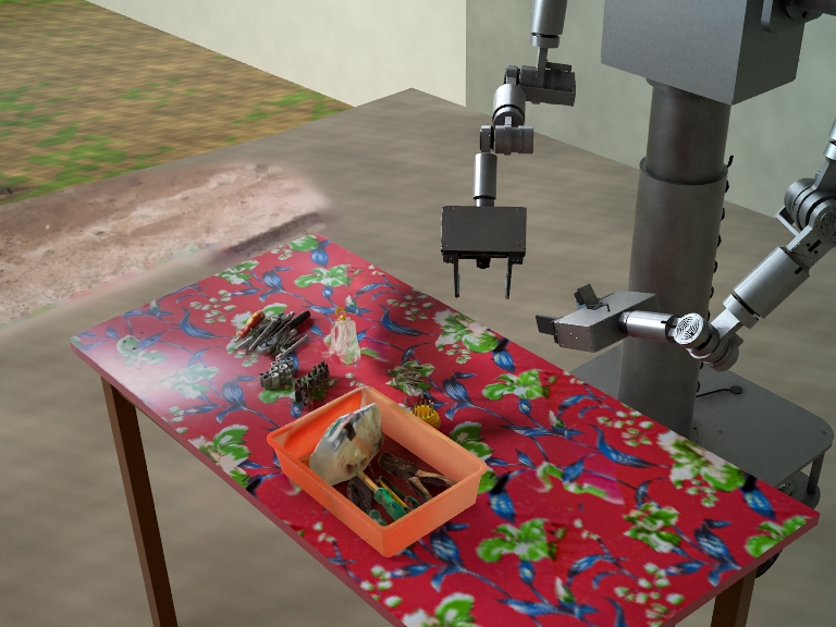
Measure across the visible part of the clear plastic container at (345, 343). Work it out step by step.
Physical size: about 10.0 cm
Edge pixels: (345, 310), (345, 365)
Size in pixels = 365 - 310 = 55 px
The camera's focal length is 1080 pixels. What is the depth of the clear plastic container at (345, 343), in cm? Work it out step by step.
Depth = focal length * physical size / size in pixels = 1080 * 10.0 / 55 = 196.4 cm
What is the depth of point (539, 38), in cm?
211.3
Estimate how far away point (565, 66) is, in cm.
215.5
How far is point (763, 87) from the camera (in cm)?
176.3
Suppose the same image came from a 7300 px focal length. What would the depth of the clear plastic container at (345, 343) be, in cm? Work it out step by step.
Depth = focal length * physical size / size in pixels = 7300 * 10.0 / 55 = 1327.3 cm
